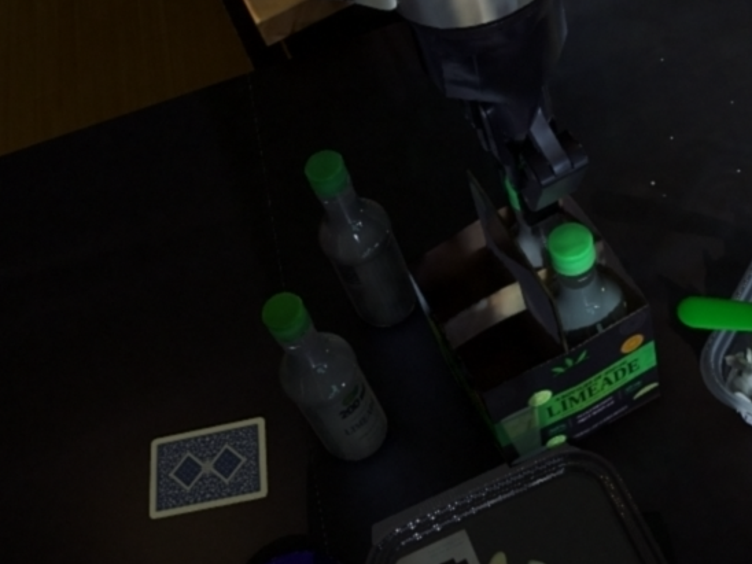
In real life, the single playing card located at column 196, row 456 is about 9 cm long.
